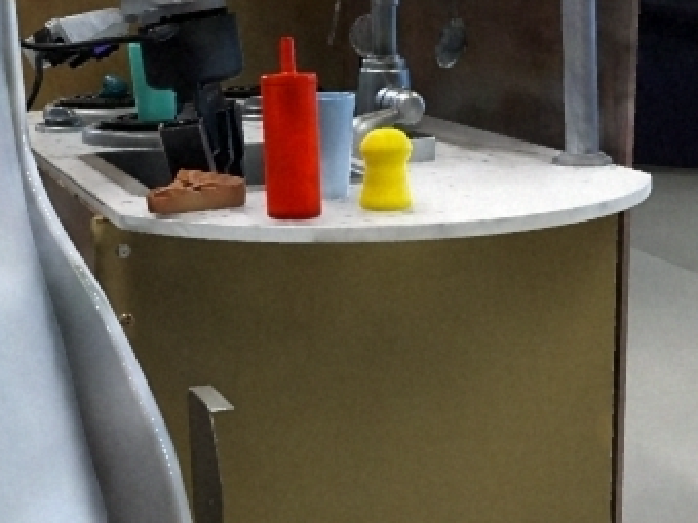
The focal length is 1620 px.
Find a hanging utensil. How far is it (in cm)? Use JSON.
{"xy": [454, 33], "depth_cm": 132.0}
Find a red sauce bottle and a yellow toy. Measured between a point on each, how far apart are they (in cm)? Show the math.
Red sauce bottle: at (286, 130), depth ≈ 98.3 cm
Yellow toy: at (395, 150), depth ≈ 100.8 cm
Offset across the image ≈ 6.8 cm
Depth offset = 100.8 - 98.3 = 2.5 cm
Total distance = √(offset across the image² + depth offset²) = √(6.8² + 2.5²) = 7.2 cm
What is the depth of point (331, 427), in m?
1.165
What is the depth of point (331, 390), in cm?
115.8
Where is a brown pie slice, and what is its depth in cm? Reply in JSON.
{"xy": [189, 183], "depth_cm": 104.9}
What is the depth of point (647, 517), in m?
2.056
